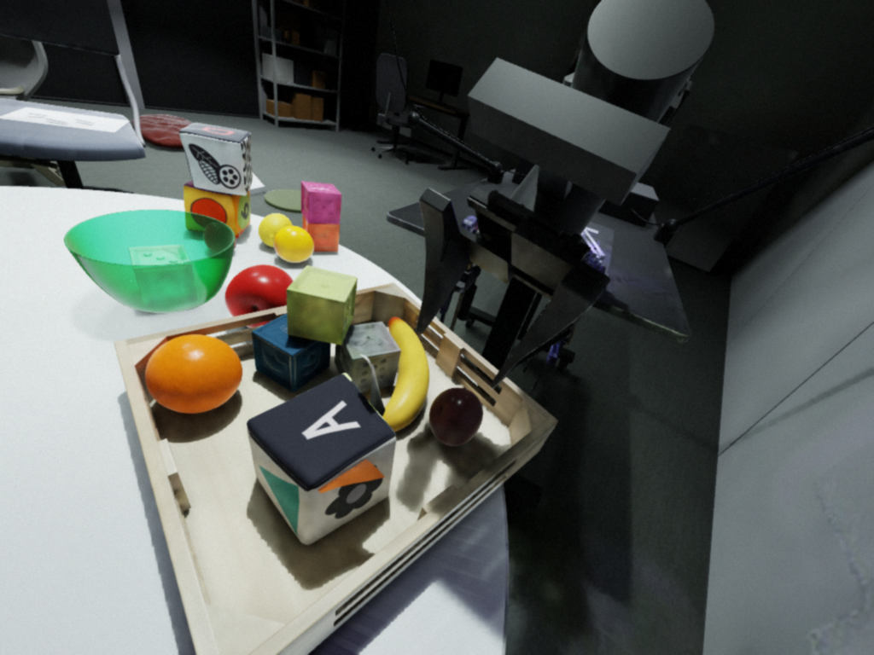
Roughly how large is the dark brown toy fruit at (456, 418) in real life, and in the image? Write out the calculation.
Physical size ≈ 5.5 cm
Endpoints: (456, 387), (456, 446)
Size in the image = 446 - 387 = 59 px
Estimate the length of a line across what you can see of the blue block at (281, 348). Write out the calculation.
Physical size ≈ 8.1 cm
Endpoints: (253, 330), (319, 373)
Size in the image = √((319 - 253)² + (373 - 330)²) = 79 px
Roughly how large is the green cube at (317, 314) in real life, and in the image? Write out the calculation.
Physical size ≈ 7.3 cm
Endpoints: (313, 339), (326, 270)
Size in the image = √((326 - 313)² + (339 - 270)²) = 70 px
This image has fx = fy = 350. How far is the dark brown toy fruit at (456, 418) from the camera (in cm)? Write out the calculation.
Distance = focal length × physical size / size in the image = 350 × 5.5 / 59 = 32.6 cm
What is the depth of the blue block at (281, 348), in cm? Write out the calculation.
Distance = focal length × physical size / size in the image = 350 × 8.1 / 79 = 35.9 cm
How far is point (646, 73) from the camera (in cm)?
16.2
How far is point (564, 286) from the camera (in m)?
0.19
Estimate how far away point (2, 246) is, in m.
0.45
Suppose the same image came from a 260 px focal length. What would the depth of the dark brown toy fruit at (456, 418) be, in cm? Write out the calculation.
Distance = focal length × physical size / size in the image = 260 × 5.5 / 59 = 24.2 cm
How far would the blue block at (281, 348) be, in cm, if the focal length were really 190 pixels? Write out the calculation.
Distance = focal length × physical size / size in the image = 190 × 8.1 / 79 = 19.5 cm
